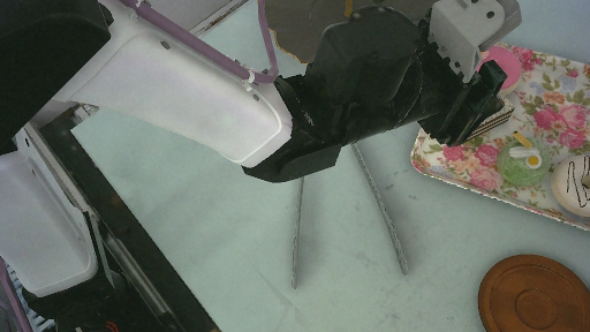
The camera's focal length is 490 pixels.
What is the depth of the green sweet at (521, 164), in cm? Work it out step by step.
Real span ≈ 5.5 cm
Edge pixels: (513, 183), (535, 138)
Apparent span = √((535 - 513)² + (183 - 138)²) = 50 px
Depth = focal length × real span / apparent span = 490 × 5.5 / 50 = 53.9 cm
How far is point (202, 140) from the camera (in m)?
0.335
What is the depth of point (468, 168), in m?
0.581
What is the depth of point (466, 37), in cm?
38.5
